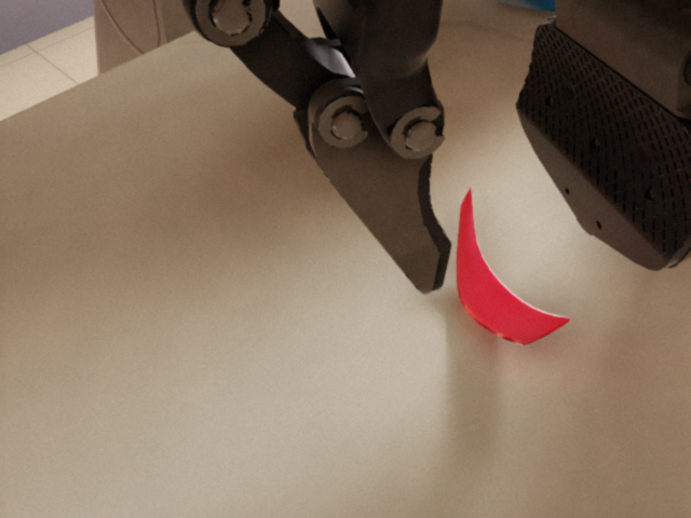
Between the spot at pixel column 356, row 111 and the red strip near column 530, row 325, the lens is nearest to the spot at pixel column 356, row 111.
The spot at pixel column 339, row 126 is at a depth of 9.6 cm.
The estimated depth of the spot at pixel column 561, row 15 from the camera is 12.6 cm.
Taking depth into account, the spot at pixel column 120, row 41 and the spot at pixel column 339, row 126 are 51.2 cm apart.
Taking depth into account, the spot at pixel column 314, row 121 and the red strip near column 530, row 325 are 7.4 cm apart.
From where the picture was taken, the spot at pixel column 598, row 216 is about 13.3 cm away.
The spot at pixel column 598, row 216 lies at a distance from the spot at pixel column 356, row 111 of about 6.5 cm.
